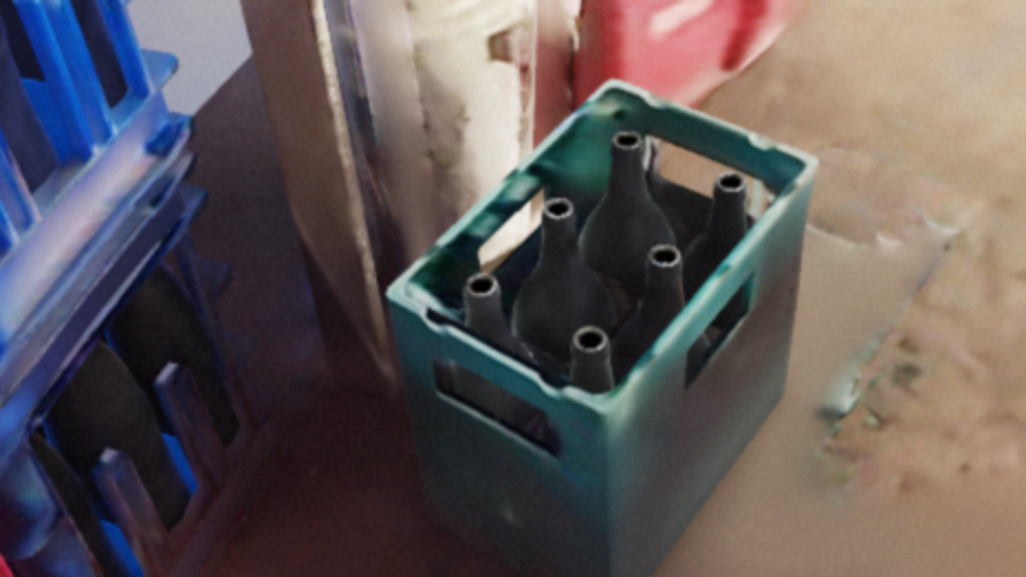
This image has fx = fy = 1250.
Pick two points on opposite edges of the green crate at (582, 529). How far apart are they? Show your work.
Physical span ≈ 43.5 cm
Edges: (447, 530), (742, 127)
Span in the image = sqrt((742 - 447)^2 + (530 - 127)^2) = 499 px
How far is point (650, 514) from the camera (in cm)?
100.8
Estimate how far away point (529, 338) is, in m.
1.067
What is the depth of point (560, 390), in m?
0.862
